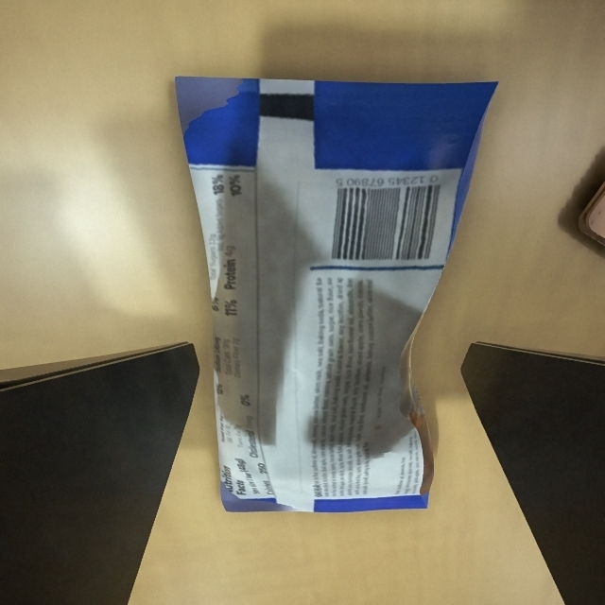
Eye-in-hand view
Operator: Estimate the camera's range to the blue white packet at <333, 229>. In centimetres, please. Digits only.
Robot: 9.6
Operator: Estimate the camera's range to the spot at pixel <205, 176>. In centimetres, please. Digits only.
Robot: 9.5
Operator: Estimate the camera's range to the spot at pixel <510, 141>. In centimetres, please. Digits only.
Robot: 10.7
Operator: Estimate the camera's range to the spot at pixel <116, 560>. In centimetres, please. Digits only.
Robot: 6.6
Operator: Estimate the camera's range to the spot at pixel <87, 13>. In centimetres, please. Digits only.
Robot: 8.9
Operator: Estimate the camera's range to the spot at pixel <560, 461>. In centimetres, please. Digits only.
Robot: 7.0
